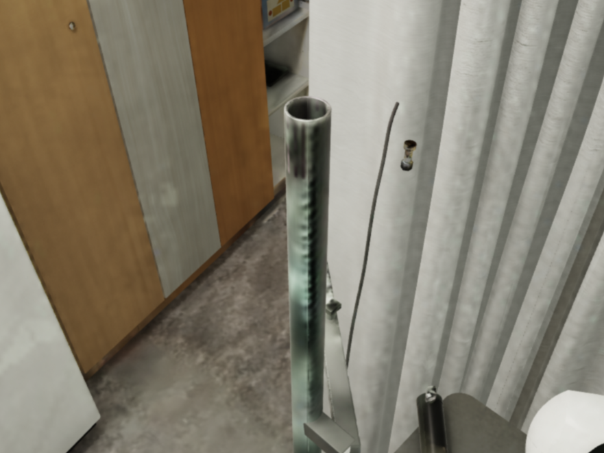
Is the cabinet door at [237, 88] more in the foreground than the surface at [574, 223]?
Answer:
no
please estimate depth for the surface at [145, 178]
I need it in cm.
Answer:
198 centimeters
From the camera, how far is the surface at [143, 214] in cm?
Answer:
205 centimeters
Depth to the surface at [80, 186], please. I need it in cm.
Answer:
178 centimeters
